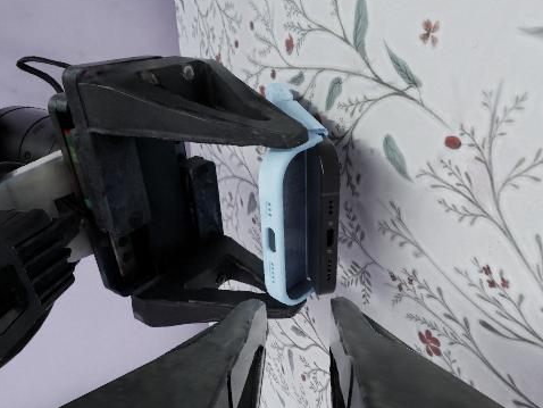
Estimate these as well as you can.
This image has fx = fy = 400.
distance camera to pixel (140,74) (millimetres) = 162
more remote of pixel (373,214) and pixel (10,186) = pixel (373,214)
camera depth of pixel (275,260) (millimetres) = 164
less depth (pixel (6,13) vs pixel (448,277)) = pixel (448,277)
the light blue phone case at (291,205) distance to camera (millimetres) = 172
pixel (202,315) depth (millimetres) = 193
